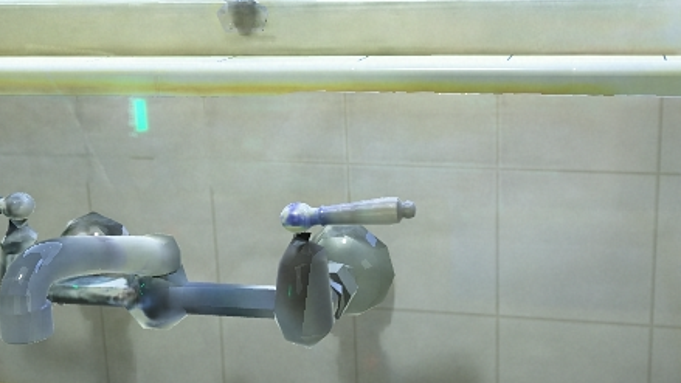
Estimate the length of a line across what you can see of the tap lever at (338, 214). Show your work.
Real size ≈ 8.5 cm
Opposite edges: (280, 219), (417, 209)
Size in the image = √((417 - 280)² + (219 - 209)²) = 137 px
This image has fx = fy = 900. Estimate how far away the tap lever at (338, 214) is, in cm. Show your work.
Distance = focal length · real size / size in the image = 900 · 8.5 / 137 = 55.8 cm
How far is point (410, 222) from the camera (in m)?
0.658
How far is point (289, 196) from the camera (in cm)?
67.4
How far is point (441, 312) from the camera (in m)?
0.670
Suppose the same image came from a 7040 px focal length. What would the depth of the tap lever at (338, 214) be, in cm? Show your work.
Distance = focal length · real size / size in the image = 7040 · 8.5 / 137 = 436.8 cm
